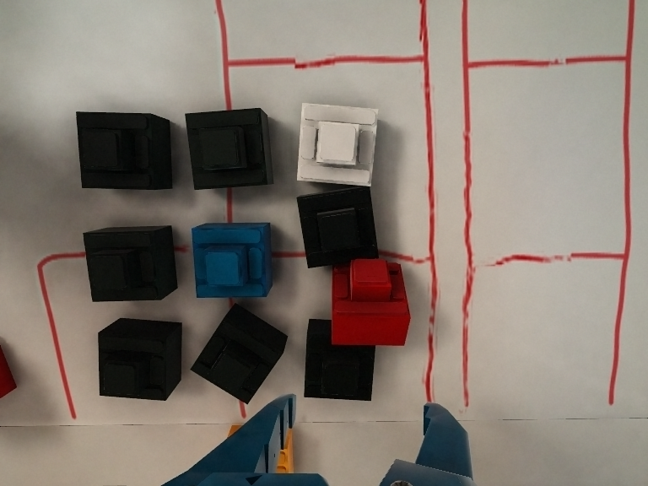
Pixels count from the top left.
Tell me how far into the scene the red block near (385,315) sits, measured from the camera. In centimeters, please. Roughly is fine. Format: JSON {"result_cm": 16}
Tell me how far into the scene the blue block near (245,263) sits, measured from the camera. In centimeters, please. Roughly is fine. Format: JSON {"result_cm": 17}
Tell me how far into the scene the black block near (148,361) sits, measured from the camera. In centimeters, please. Roughly is fine. Format: JSON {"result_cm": 18}
